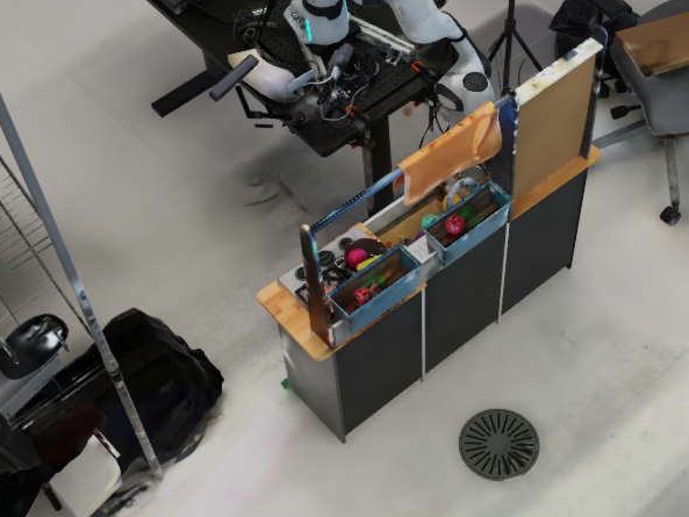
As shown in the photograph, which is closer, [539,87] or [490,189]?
[539,87]

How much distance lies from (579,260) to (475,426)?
2.451ft

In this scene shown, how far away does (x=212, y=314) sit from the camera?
408.3 centimetres

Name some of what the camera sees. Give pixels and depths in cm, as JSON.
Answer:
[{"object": "orange towel", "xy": [417, 171], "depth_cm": 303.0}, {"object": "teal bin", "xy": [488, 196], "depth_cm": 342.7}]

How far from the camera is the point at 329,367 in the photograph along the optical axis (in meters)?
3.412

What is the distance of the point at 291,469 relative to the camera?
3722 mm

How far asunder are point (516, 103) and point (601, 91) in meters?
1.494

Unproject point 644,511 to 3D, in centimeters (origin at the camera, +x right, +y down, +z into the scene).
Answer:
(90.4, 76.4, 356.9)

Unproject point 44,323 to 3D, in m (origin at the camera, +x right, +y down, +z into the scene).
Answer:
(-0.761, 0.165, 3.028)

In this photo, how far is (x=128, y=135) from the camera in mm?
4589

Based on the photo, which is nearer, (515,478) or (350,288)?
(350,288)

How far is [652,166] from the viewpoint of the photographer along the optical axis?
434.4 cm

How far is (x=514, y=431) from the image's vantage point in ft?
12.305

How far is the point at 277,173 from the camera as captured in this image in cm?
443.3

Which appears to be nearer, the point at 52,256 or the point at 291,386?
the point at 291,386

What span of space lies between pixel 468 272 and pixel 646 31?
43.70 inches

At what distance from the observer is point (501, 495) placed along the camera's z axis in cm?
362.8

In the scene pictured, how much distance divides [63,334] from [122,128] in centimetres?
172.8
